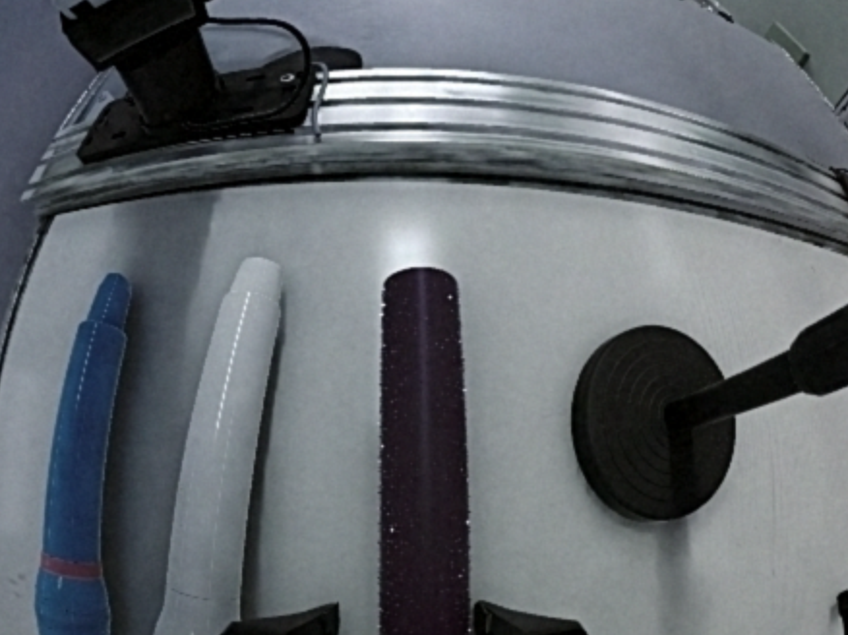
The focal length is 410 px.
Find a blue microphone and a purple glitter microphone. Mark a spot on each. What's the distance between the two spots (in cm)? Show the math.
Blue microphone: pixel (80, 589), depth: about 13.0 cm
Purple glitter microphone: pixel (432, 527), depth: about 14.1 cm
Offset across the image: about 18.0 cm
Depth offset = 14.1 - 13.0 = 1.1 cm
Straight-line distance = sqrt(offset across the image^2 + depth offset^2) = sqrt(18.0^2 + 1.1^2) = 18.0 cm
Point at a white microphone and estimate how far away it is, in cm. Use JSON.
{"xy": [192, 591], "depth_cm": 13.0}
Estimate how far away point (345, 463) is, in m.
0.190
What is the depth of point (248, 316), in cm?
18.3
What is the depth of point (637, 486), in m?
0.168
